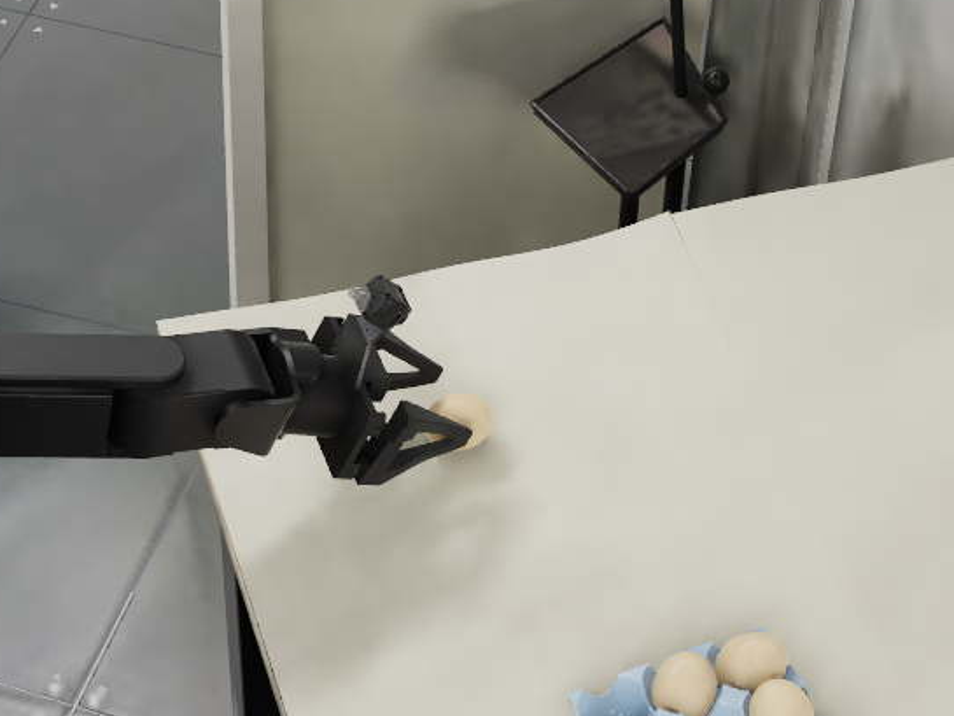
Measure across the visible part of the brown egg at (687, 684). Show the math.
True size ≈ 4.0 cm
Edge pixels: (655, 675), (715, 692)
Size in the image = sqrt((715 - 655)^2 + (692 - 675)^2) = 62 px
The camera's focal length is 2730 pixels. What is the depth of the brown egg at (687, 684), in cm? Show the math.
Depth = focal length * true size / size in the image = 2730 * 4.0 / 62 = 176.1 cm
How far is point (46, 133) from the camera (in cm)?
337.3
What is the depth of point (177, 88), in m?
3.430
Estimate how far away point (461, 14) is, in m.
2.746
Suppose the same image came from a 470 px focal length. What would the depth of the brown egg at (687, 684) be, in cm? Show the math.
Depth = focal length * true size / size in the image = 470 * 4.0 / 62 = 30.3 cm
